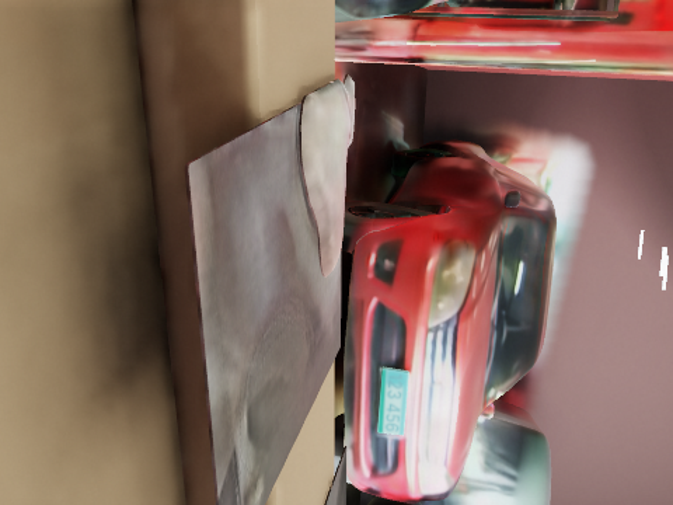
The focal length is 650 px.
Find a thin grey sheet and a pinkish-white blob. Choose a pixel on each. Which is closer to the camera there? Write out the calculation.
Thin grey sheet: at (257, 241), depth: about 15.9 cm
Pinkish-white blob: at (321, 111), depth: about 19.2 cm
Comparison: 15.9 < 19.2
Closer: thin grey sheet
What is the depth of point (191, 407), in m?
0.190
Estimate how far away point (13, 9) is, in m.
0.116
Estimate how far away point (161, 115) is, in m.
0.159
